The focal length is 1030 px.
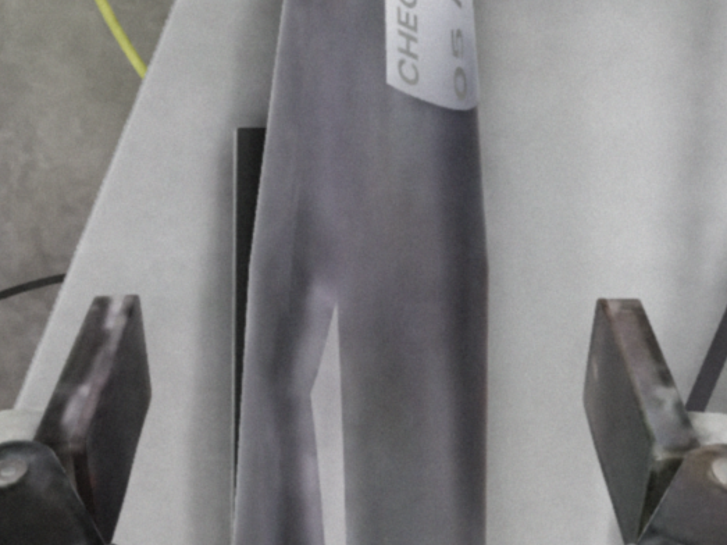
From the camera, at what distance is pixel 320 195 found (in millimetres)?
179

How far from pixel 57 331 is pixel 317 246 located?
7.5cm

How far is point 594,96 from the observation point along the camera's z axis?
0.221 m

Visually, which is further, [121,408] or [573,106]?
[573,106]

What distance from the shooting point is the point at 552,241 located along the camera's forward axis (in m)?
0.223

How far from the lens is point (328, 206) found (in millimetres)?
179

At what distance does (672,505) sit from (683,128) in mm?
122

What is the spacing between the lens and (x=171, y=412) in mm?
224

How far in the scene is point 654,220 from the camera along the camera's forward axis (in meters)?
0.223

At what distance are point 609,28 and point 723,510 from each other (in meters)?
0.129

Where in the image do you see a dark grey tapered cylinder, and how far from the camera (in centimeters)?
[335, 302], 17.8 centimeters

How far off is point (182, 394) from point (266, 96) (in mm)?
67

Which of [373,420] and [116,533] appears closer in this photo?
[373,420]

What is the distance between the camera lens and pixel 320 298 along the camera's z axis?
0.178 m

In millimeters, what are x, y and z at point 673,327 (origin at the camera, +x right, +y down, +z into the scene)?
(67, 12, 225)

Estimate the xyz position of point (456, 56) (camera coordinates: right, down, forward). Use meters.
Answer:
(0.017, -0.039, 0.187)

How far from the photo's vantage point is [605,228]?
223 millimetres

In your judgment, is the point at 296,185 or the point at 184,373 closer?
the point at 296,185
